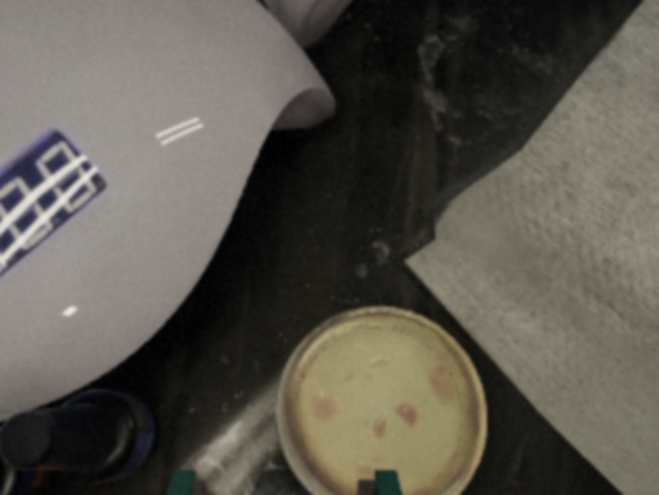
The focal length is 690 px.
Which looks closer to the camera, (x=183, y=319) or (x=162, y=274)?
(x=162, y=274)

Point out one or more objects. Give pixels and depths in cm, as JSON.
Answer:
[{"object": "shallow round dish", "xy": [390, 367], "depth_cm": 21.8}, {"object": "white uv lamp", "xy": [38, 181], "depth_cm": 14.9}]

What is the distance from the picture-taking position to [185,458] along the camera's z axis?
0.711 feet

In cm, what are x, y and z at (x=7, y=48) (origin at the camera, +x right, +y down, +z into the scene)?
(-7.3, -4.5, 15.2)

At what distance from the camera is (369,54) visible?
0.828ft

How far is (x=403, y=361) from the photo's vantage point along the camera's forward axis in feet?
0.717

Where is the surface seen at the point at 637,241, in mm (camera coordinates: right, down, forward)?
(103, -2, 234)

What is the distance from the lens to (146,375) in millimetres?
223

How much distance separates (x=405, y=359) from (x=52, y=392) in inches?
4.22

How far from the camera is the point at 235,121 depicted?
17.1 cm

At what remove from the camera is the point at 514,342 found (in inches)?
8.88

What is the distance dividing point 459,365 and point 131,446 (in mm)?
101

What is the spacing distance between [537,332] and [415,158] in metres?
0.072

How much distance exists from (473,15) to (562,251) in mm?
95

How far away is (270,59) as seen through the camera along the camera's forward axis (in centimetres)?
19.1

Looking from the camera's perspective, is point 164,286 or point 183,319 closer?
point 164,286

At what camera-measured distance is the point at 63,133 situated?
0.151 metres
